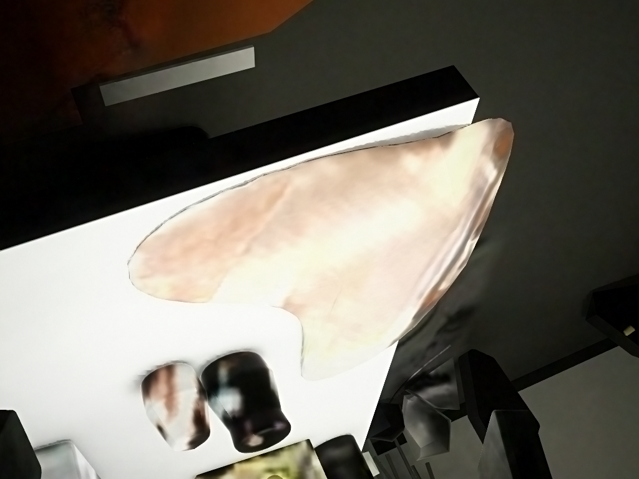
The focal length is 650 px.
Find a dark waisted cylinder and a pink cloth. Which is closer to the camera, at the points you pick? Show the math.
Dark waisted cylinder: at (246, 394), depth ≈ 49.1 cm
Pink cloth: at (309, 228), depth ≈ 40.1 cm
Depths: 40.1 < 49.1
Answer: pink cloth
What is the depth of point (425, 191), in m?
0.419
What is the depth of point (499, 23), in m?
1.370
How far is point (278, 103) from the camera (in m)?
1.279
